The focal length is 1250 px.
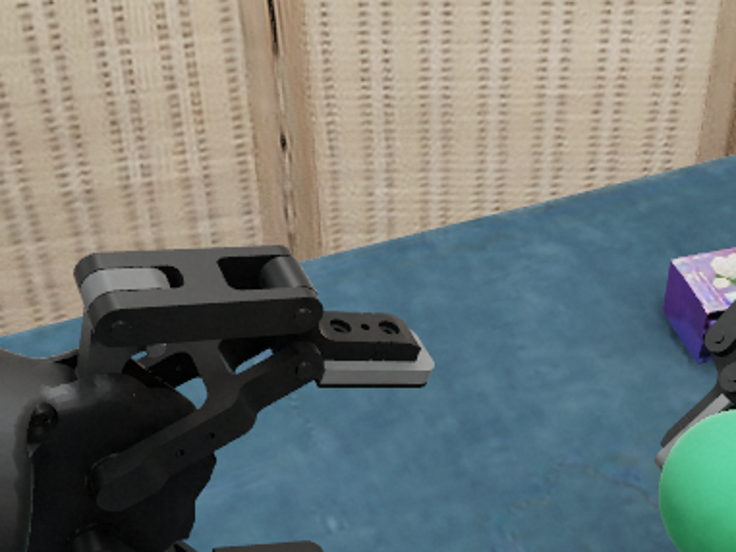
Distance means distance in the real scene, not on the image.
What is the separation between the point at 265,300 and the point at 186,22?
102.0 cm

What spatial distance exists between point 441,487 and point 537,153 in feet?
2.462

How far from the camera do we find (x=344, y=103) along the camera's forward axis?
1.365m

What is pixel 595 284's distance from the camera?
0.835m

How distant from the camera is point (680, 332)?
788 millimetres

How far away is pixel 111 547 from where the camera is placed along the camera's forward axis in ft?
1.139

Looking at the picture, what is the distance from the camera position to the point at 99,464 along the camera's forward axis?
13.20 inches

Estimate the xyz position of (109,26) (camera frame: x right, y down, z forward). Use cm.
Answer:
(-26.0, -25.3, 128.7)

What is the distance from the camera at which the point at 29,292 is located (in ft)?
4.888

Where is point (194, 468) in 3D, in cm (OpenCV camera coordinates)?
(-4.8, 5.3, 35.1)

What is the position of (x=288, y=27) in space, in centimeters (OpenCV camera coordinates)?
(-8.1, -25.8, 130.6)

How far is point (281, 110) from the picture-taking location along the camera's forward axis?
1.373 m

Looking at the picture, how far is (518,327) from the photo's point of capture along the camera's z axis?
80.5cm

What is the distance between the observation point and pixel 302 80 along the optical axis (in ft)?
4.415
